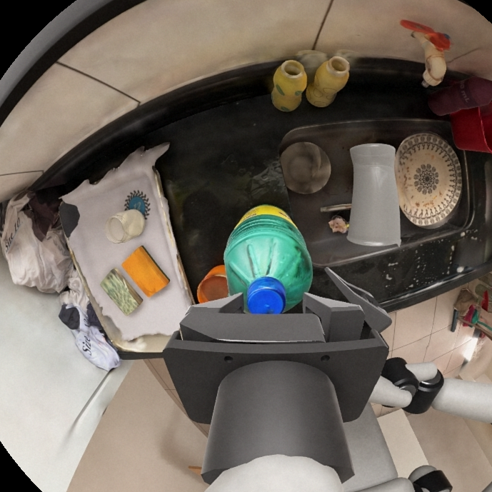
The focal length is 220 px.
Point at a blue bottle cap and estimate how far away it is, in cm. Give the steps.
Position in the image: (263, 295)
Opposite edges: (247, 295), (285, 295)
Size in the image = 285 − 247 = 38 px
Physical size ≈ 3.2 cm
Distance from the camera = focal length × physical size / size in the image = 220 × 3.2 / 38 = 18.5 cm
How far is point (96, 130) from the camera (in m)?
0.28
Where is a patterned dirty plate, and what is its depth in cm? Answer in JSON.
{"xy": [425, 163], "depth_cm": 47.2}
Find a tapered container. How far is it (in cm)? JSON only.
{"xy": [373, 197], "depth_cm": 45.2}
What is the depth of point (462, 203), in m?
0.48
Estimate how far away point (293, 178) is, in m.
0.56
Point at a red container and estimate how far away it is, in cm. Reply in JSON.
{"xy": [488, 138], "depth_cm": 34.6}
